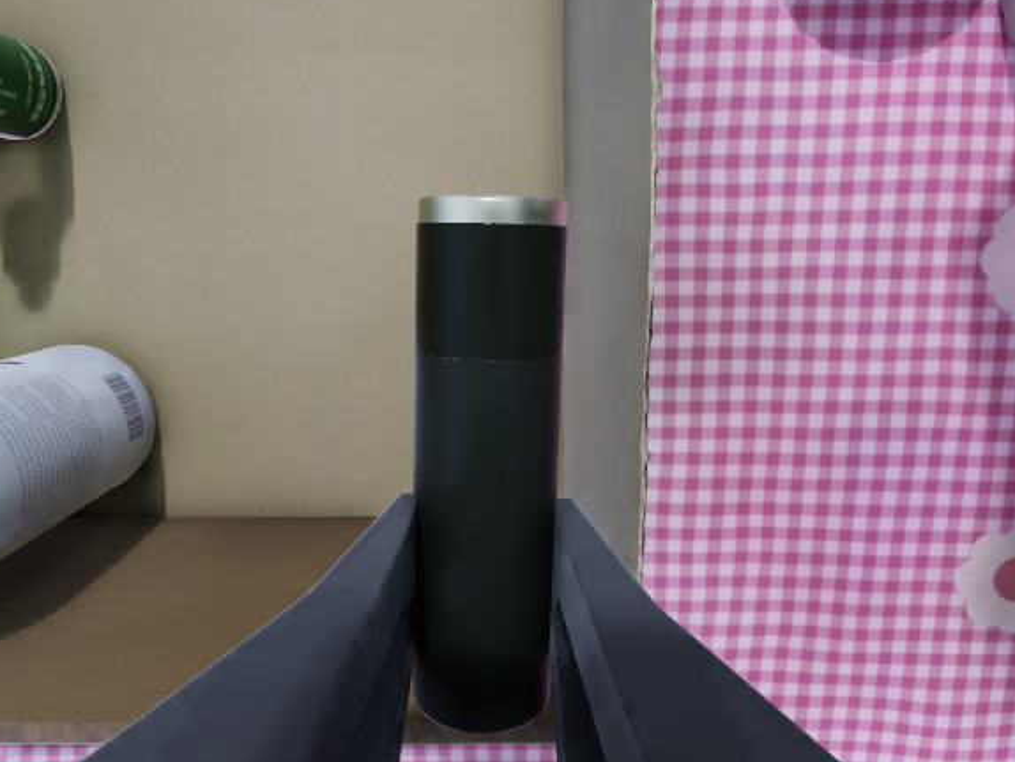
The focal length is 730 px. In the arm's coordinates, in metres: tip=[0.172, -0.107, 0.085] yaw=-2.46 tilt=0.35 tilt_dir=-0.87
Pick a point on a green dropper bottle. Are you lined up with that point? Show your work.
Green dropper bottle: at (11, 89)
Going straight down, the gripper lands at: (486, 515)
Error right in the picture ≈ -0.139 m
Error up in the picture ≈ 0.082 m
Picture right, in the arm's axes = (cos(yaw), sin(yaw)) = (cos(-2.46), sin(-2.46)) = (-0.777, -0.630)
Picture up, in the arm's axes = (-sin(yaw), cos(yaw)) = (0.630, -0.777)
Move = error right * picture right + error up * picture up = -0.139 * (-0.777, -0.630) + 0.082 * (0.630, -0.777) = (0.160, 0.024) m
Target = tip + move = (0.172, -0.107) + (0.160, 0.024) = (0.332, -0.083) m
Distance to move = sqrt(0.160^2 + 0.024^2) = 0.162 m
Lined up (within 0.02 m)? 0.162 >= 0.02, so no
